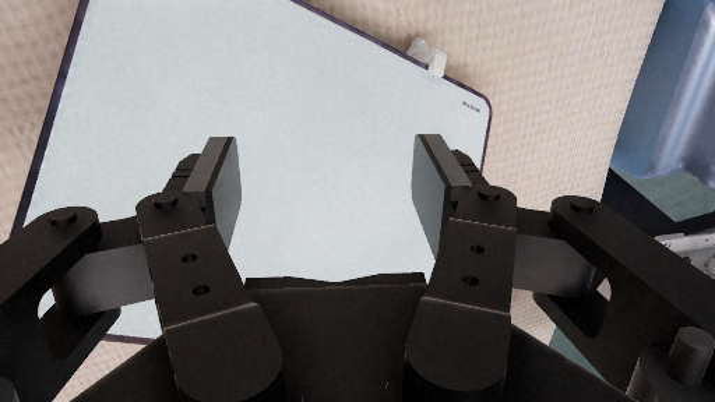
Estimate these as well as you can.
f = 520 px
(1) Give the two-axis move, ignoring depth, that centers the gripper on the spot at (134,310). Answer in cm. Use a full sentence.
Solution: In its own frame, the gripper should go toward the spot at (134,310) by 10.4 cm to the left and 12.0 cm down.
(2) Across and up/down, how far is the spot at (169,49) from where the TCP is pointing? Answer in cm. Use a full sentence.
Solution: The in-plane displacement between the gripper axis and the spot at (169,49) amounts to 8.3 cm to the left and 0.1 cm up.
(3) Would you say the spot at (441,62) is left or right of the gripper? Use a full sentence.
Solution: Measured against the claw, the spot at (441,62) lies right.
(4) Along the tool's pointing axis, how far past the tip is the spot at (134,310)? Answer in cm. Use a full sentence.
Solution: Measured along the approach axis, the fingertips are short of the spot at (134,310) by 8.9 cm.
(5) The spot at (169,49) — how far ahead of the fingertips along the approach axis? Answer in cm. Use a full sentence.
Solution: The gripper's remaining advance to be level with the spot at (169,49) is 16.4 cm.
